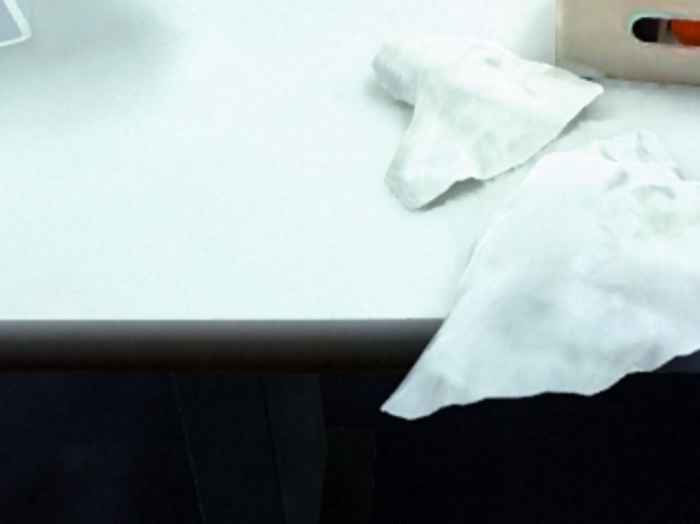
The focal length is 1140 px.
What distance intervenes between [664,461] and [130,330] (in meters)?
1.081

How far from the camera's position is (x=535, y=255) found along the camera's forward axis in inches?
17.38

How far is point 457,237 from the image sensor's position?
1.637 feet

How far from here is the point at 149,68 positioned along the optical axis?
2.236 ft

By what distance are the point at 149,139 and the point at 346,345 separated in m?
0.199

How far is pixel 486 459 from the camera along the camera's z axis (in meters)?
1.446

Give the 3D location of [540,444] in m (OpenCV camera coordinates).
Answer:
(0.246, 0.234, 1.460)

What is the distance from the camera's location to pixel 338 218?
0.521 meters

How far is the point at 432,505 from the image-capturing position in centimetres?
139.0

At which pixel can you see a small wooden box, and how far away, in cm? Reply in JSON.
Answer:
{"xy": [610, 10], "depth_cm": 59.7}

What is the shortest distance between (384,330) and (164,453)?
43.57 inches

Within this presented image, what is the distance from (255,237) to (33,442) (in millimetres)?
1136

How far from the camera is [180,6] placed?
764 millimetres

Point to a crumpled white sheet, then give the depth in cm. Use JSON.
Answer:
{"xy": [637, 234], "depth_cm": 45.5}

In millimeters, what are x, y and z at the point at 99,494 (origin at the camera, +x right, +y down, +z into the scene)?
(-312, 290, 1462)

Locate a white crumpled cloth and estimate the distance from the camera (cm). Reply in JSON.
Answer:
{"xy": [481, 120], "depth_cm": 56.1}

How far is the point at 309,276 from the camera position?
484mm
